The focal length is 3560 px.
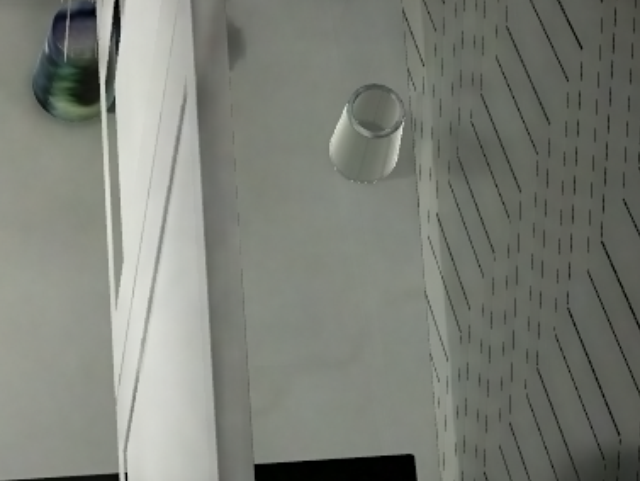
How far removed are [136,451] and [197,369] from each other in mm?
616

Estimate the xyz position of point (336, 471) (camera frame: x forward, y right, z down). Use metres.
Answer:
(3.031, 0.014, 0.197)

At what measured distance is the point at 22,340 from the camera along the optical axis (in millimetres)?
3390

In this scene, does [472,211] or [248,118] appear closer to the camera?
[472,211]

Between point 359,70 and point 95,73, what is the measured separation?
285 mm

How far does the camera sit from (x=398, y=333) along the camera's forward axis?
11.254ft

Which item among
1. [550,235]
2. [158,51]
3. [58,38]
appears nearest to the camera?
[158,51]

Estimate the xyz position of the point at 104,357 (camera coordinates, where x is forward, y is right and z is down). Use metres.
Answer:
(3.392, -0.205, 0.112)

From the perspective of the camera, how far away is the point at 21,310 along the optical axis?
340.0 cm

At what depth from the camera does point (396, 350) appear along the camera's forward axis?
342.4 cm

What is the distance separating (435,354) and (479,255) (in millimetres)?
294

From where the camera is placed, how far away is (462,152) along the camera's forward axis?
3.197m

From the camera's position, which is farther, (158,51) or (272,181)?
(272,181)

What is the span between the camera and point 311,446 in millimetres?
3383

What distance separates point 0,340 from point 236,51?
1.245ft

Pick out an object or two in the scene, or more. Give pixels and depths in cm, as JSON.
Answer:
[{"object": "tumbler", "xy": [376, 121], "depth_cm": 338.9}]

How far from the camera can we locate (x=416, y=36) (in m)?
3.459

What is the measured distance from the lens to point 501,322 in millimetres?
3013
